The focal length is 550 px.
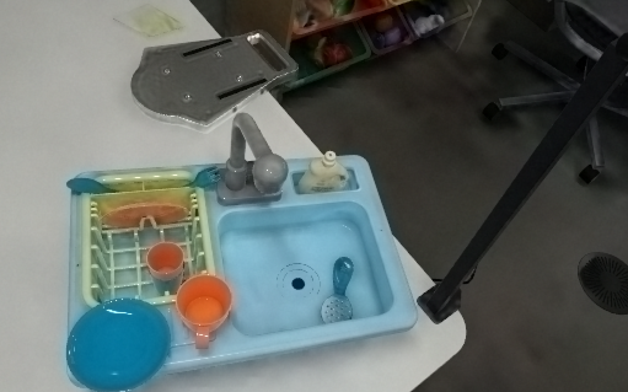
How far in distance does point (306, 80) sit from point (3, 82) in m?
0.929

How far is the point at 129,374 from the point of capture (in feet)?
1.888

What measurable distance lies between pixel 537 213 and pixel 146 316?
148.6 cm

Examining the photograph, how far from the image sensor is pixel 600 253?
1.717 m

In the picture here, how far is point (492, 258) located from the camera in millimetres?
1646

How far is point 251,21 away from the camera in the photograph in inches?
63.60

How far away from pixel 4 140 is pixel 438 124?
1426 mm

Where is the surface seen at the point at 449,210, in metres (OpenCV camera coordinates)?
(0.431, 0.047, 1.726)

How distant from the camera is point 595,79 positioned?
0.417m

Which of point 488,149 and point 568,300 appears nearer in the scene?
point 568,300

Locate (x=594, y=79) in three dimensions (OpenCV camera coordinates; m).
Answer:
(0.219, -0.091, 0.418)

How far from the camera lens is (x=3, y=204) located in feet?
2.559

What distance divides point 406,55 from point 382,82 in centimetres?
20.0

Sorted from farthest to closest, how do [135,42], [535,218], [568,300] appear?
[535,218] → [568,300] → [135,42]

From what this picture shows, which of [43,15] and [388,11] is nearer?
[43,15]

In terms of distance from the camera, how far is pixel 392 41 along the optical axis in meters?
1.911

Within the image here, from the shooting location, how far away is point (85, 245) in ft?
2.123
